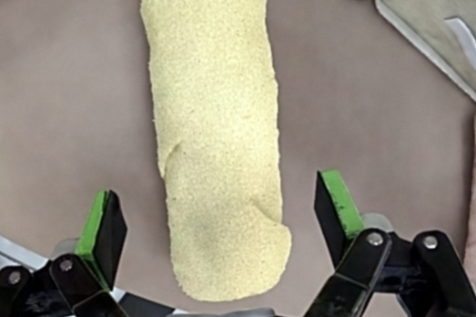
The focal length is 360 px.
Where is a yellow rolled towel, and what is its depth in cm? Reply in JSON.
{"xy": [236, 160], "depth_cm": 19.6}
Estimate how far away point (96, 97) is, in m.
0.260
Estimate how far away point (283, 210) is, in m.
0.294
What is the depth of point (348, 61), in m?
0.302
